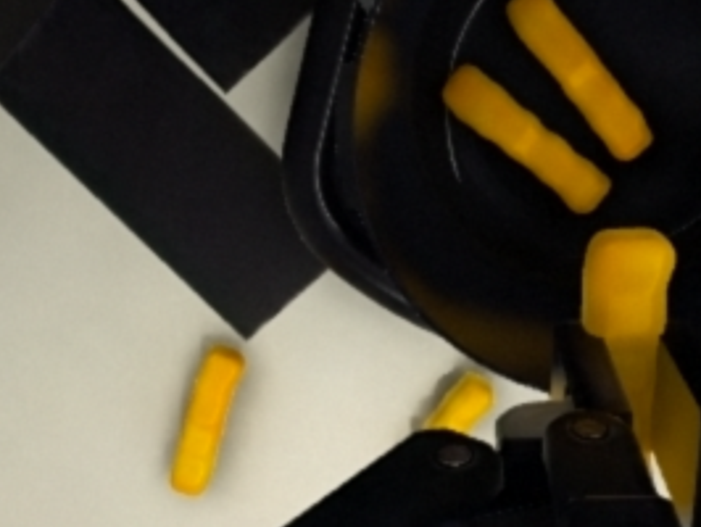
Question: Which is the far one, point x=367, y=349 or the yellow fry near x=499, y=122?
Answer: point x=367, y=349

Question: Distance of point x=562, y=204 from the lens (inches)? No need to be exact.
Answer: ~11 inches

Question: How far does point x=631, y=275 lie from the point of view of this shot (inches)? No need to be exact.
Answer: ~6 inches

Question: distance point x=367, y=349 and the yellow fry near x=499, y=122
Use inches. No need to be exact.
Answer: ~3 inches

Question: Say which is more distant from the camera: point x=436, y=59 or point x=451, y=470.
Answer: point x=436, y=59

